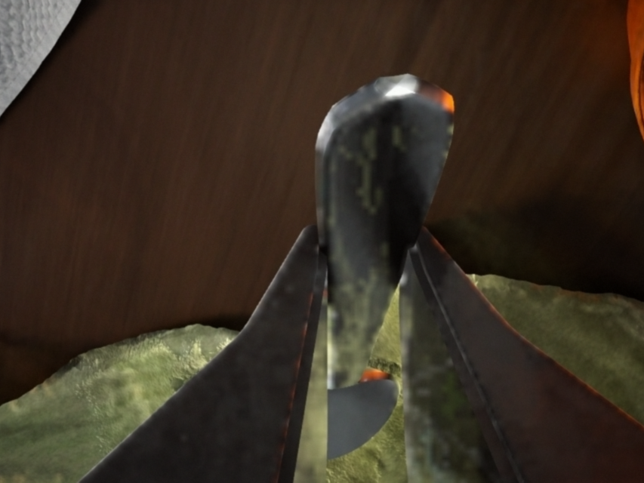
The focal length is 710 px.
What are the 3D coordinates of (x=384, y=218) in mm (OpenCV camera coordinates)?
(7, -2, 75)

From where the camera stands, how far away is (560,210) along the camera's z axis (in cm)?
27.8

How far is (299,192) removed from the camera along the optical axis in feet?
0.996

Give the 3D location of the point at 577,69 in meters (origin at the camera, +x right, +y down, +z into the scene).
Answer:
(0.091, -0.061, 0.252)

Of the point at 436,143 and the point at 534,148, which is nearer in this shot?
the point at 436,143

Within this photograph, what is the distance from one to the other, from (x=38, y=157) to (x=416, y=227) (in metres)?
0.290

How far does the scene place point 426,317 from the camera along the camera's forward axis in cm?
7.0

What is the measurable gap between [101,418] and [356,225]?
0.348 meters

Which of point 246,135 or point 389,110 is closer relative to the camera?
point 389,110

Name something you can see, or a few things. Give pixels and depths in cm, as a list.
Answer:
- small spoon [379, 155]: 6.5 cm

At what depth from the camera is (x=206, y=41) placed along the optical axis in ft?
0.926

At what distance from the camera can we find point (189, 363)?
13.43 inches

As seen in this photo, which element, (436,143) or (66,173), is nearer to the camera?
(436,143)

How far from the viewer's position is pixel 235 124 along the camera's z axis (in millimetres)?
296

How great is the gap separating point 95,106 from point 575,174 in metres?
0.201

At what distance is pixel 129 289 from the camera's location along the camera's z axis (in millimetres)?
353

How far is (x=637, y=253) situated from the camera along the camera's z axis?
0.278 meters

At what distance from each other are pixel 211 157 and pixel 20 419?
18.4 cm
